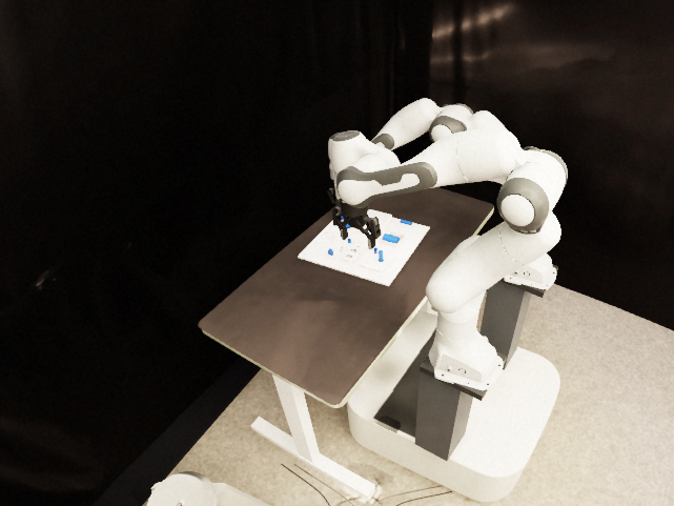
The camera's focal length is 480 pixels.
Relative to the camera, point 531,428 sits at a depth of 1.7 m.
Looking at point 456,106 and point 454,211, the camera sits closer to point 456,106.
Seen from the camera, of point 344,209 and point 616,382 the further one is point 616,382.
Looking through the camera, point 454,326 is about 1.2 m away.
The distance of point 616,382 from point 344,209 is about 1.8 m.
Along the camera's viewing axis, point 426,196 is 2.1 m out.
Point 456,106 lies at a distance from point 531,428 of about 1.2 m.
